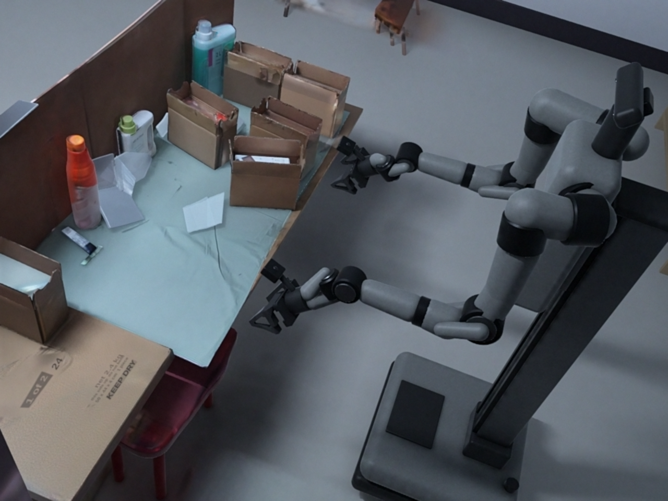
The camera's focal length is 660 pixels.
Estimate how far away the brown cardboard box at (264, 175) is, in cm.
206.4
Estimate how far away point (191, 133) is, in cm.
214.4
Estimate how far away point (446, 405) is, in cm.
211.4
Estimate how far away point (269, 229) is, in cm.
203.7
